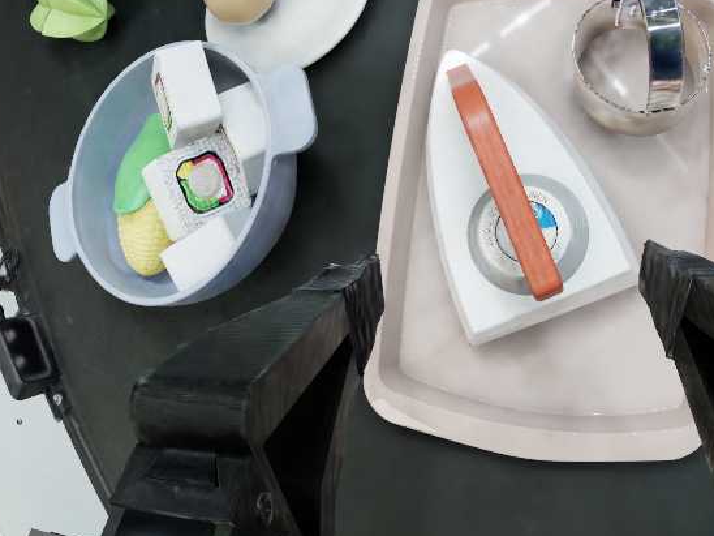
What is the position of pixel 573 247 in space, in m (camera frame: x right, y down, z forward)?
(0.079, -0.007, 0.206)

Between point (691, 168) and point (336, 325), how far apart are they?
0.605 feet

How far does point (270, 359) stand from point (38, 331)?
0.32 metres

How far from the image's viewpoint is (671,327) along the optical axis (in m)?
0.12

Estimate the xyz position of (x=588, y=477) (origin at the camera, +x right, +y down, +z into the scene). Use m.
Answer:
(0.095, 0.091, 0.228)

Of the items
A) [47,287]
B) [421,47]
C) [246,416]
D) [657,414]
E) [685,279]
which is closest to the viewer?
[246,416]

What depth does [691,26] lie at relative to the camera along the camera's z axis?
0.20m

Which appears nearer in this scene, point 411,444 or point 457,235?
point 457,235

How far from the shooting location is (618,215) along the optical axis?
0.755 ft

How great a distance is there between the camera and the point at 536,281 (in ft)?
0.56

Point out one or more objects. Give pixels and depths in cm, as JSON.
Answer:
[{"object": "silver biscuit cutter", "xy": [670, 37], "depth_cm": 16.3}, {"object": "white sushi slice", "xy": [186, 99], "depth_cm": 23.8}]

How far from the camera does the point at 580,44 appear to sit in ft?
0.75

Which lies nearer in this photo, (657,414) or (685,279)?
(685,279)

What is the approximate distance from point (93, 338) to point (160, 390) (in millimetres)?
282

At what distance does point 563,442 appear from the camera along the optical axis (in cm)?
22.2

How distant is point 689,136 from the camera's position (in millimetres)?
220

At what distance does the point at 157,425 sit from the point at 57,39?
1.290 feet

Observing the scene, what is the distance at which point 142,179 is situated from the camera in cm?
26.2
